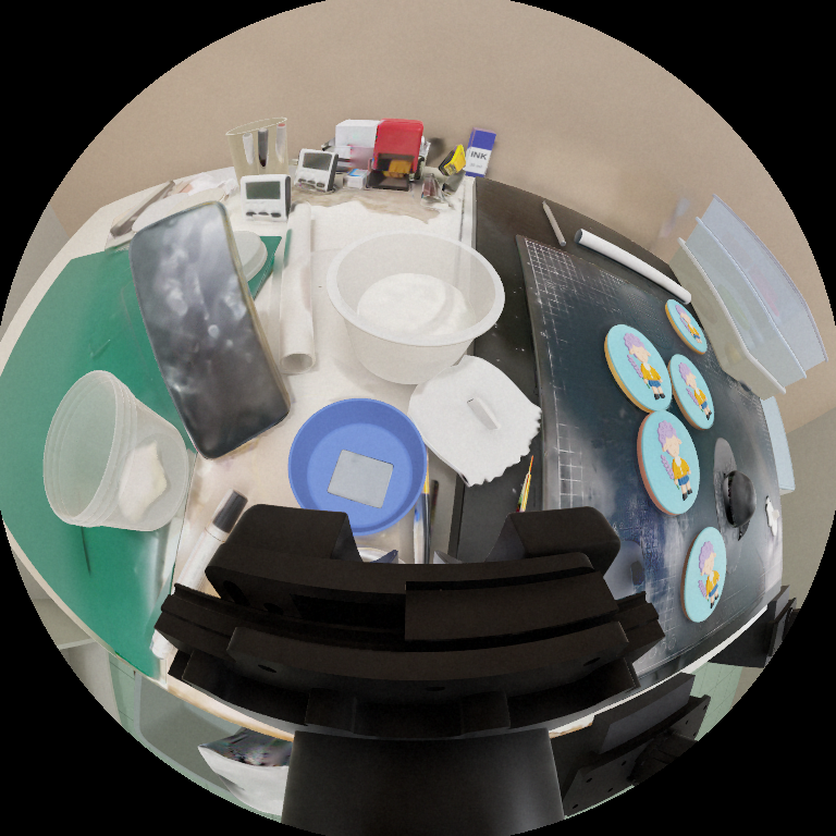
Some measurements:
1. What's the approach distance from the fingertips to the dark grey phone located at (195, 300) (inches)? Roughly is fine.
2
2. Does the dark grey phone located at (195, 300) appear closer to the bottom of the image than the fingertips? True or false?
false
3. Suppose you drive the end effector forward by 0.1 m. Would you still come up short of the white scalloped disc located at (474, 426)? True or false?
false
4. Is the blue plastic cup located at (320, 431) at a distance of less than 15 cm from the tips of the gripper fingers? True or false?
true
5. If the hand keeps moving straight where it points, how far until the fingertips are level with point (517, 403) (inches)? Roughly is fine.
3
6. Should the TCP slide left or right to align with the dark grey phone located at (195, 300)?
left
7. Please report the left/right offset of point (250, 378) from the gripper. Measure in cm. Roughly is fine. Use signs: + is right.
-11
